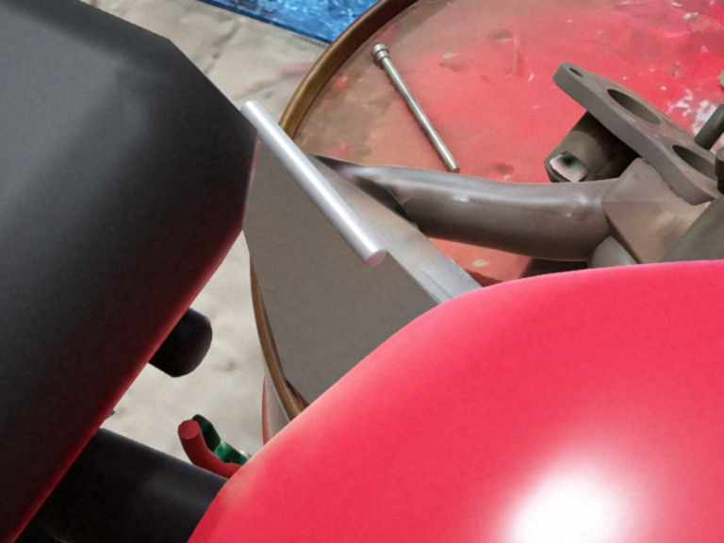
Q1. camera to the surface at (67,375) distance pls
[A] 28.7 inches
[B] 18.9 inches
[C] 12.4 inches
A1. [B] 18.9 inches

Q2. Depth to the surface at (137,178), please.
[A] 9.8 inches
[B] 2.4 inches
[C] 4.9 inches
[D] 19.7 inches
A2. [D] 19.7 inches

Q3. The surface at (111,246) — depth?
[A] 29.0 inches
[B] 19.3 inches
A3. [B] 19.3 inches

Q4. How much distance lies between the surface at (67,375) and the surface at (111,246), point to point?
[A] 3.5 inches
[B] 1.6 inches
A4. [B] 1.6 inches

Q5. For this image, is the camera closer to the surface at (87,163) or not, when compared with the surface at (636,224)?
[A] Yes
[B] No
A5. [A] Yes

Q6. How far apart, point to point, are the surface at (137,178) and the surface at (636,224)?
[A] 16.7 inches
[B] 9.7 inches
[C] 3.3 inches
[D] 5.6 inches
A6. [A] 16.7 inches

Q7. Distance of the surface at (145,527) from the lens?
[A] 10.0 inches
[B] 21.6 inches
A7. [B] 21.6 inches

Q8. How far is the surface at (87,163) to the surface at (145,527)?
[A] 9.4 inches
[B] 5.2 inches
A8. [B] 5.2 inches

